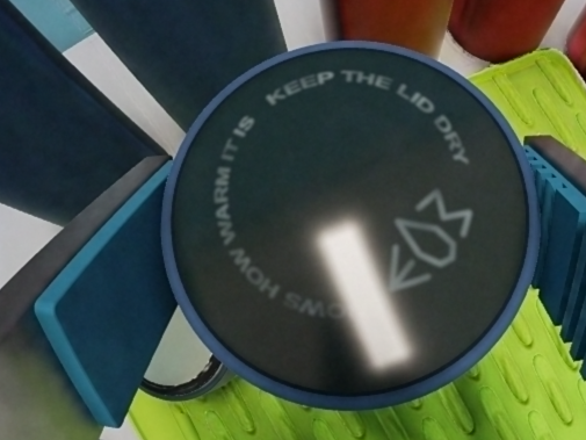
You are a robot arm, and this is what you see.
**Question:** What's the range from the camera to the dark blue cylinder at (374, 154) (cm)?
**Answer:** Depth: 7 centimeters.

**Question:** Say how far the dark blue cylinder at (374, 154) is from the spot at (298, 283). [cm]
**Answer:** They're about 2 centimeters apart.

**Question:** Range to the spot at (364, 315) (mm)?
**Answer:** 63 millimeters or so.

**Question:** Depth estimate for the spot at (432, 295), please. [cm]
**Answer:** Somewhere near 6 centimeters.

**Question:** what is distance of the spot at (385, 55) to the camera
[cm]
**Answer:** Its depth is about 7 centimeters.

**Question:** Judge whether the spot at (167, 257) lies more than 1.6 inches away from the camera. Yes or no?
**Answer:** Yes.

